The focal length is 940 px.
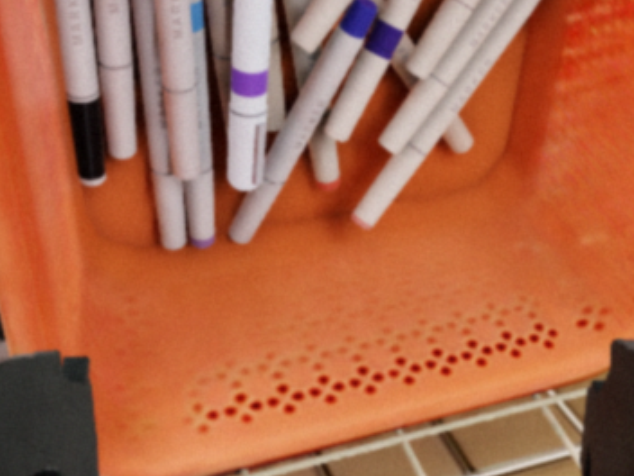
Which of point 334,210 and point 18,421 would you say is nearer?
point 18,421

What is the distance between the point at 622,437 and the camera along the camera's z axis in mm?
76

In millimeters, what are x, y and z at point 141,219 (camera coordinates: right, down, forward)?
(-71, -8, 385)

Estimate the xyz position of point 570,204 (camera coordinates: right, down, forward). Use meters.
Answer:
(0.109, -0.014, 0.402)

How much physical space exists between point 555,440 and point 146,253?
0.204 m

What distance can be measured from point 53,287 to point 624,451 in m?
0.228

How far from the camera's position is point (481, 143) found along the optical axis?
0.421 metres

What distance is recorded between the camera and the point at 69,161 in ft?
1.131

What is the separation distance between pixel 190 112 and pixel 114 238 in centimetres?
7.6

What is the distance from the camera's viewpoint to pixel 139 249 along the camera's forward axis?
39.3 cm

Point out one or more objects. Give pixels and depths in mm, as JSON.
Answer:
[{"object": "white marker", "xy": [245, 74], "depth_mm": 332}]

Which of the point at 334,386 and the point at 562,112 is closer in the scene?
the point at 334,386

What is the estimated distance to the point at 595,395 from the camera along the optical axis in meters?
0.085

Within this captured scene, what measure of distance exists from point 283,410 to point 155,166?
0.341ft

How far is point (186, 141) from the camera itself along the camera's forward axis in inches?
13.58

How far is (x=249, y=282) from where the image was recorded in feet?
1.284

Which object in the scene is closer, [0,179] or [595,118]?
[0,179]

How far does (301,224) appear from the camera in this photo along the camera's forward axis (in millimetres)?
411
